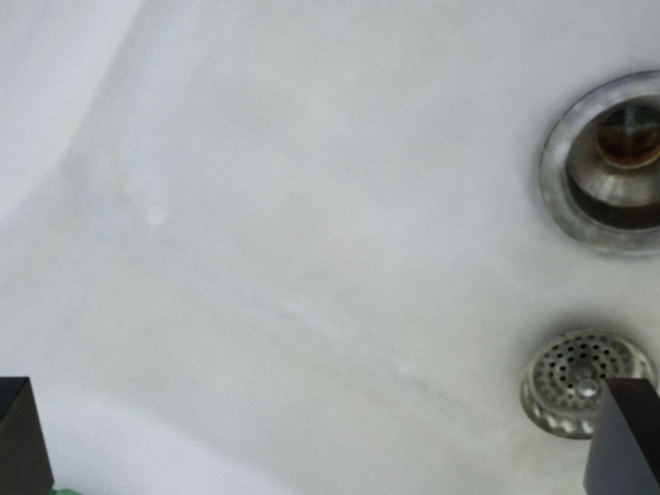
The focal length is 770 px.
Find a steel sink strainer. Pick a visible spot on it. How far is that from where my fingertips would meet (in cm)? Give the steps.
Where the fingertips would meet: at (320, 377), depth ≈ 13.0 cm
Steel sink strainer: at (589, 368), depth ≈ 48.4 cm
Forward = object depth - fingertip depth = 48.4 - 13.0 = 35.4 cm
Right of the fingertips ≈ 15.7 cm
Down from the fingertips ≈ 3.7 cm
Distance = sqrt(forward^2 + right^2 + down^2) = sqrt(35.4^2 + 15.7^2 + 3.7^2) = 38.9 cm
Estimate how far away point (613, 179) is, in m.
0.467
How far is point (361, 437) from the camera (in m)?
0.483
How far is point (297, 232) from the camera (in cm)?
47.0
